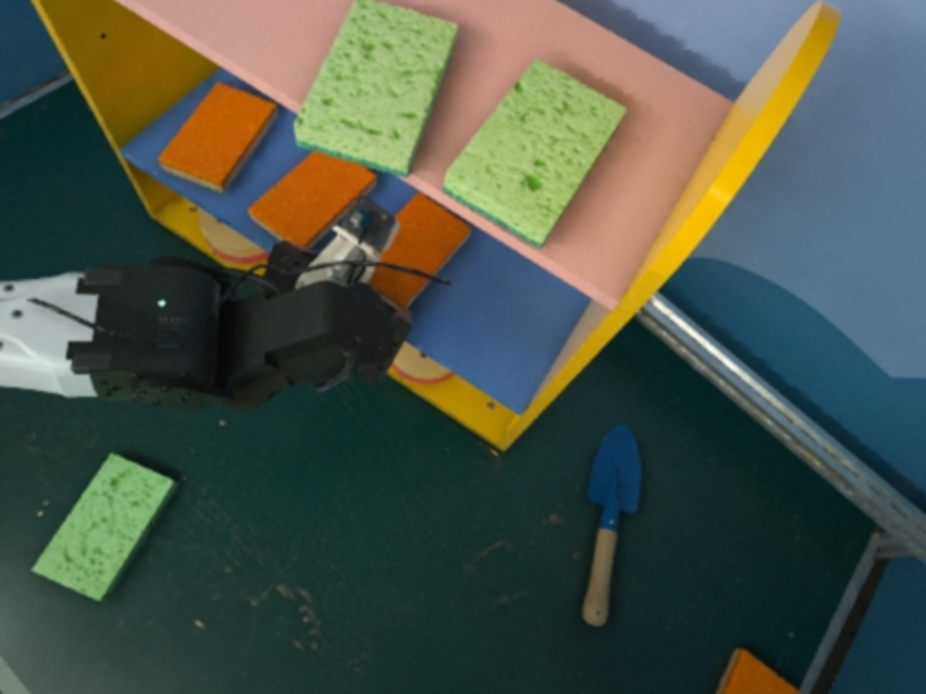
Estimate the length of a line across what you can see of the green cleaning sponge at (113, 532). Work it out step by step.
Physical size: about 7.3 cm
Endpoints: (73, 507), (139, 548)
Size in the image = sqrt((139 - 73)^2 + (548 - 507)^2) = 78 px
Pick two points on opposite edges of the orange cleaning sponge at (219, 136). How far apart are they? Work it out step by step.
Physical size: about 7.2 cm
Endpoints: (191, 117), (249, 157)
Size in the image = sqrt((249 - 191)^2 + (157 - 117)^2) = 70 px
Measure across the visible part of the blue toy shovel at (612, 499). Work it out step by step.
Physical size: about 21.2 cm
Endpoints: (600, 625), (620, 424)
Size in the image = sqrt((620 - 600)^2 + (625 - 424)^2) = 202 px
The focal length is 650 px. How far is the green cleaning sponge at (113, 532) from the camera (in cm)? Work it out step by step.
Distance from the camera = focal length * physical size / size in the image = 650 * 7.3 / 78 = 60.8 cm
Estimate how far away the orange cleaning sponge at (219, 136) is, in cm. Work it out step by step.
Distance from the camera = focal length * physical size / size in the image = 650 * 7.2 / 70 = 66.9 cm
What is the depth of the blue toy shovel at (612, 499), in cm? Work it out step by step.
Distance from the camera = focal length * physical size / size in the image = 650 * 21.2 / 202 = 68.2 cm
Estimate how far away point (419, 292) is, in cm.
64.1
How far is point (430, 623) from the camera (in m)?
0.646
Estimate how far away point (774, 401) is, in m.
0.720
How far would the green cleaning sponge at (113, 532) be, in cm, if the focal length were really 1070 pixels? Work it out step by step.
Distance from the camera = focal length * physical size / size in the image = 1070 * 7.3 / 78 = 100.1 cm
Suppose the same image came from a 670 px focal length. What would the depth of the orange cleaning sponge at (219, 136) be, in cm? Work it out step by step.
Distance from the camera = focal length * physical size / size in the image = 670 * 7.2 / 70 = 68.9 cm
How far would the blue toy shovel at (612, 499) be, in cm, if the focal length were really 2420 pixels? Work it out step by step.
Distance from the camera = focal length * physical size / size in the image = 2420 * 21.2 / 202 = 254.0 cm
